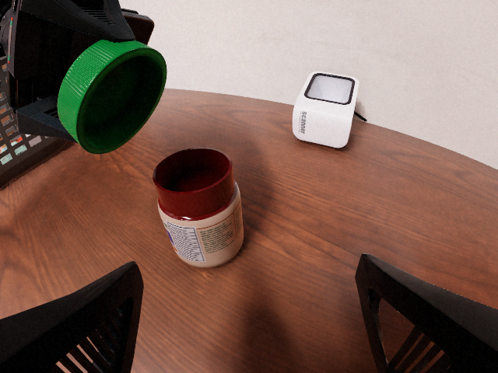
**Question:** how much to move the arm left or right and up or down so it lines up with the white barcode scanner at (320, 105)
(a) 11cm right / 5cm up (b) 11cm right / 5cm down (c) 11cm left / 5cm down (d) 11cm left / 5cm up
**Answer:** a

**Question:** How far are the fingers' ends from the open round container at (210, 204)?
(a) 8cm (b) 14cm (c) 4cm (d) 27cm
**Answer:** a

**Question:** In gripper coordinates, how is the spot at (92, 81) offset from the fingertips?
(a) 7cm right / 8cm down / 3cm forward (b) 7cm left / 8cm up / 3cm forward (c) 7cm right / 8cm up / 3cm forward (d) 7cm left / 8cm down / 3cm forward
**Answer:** b

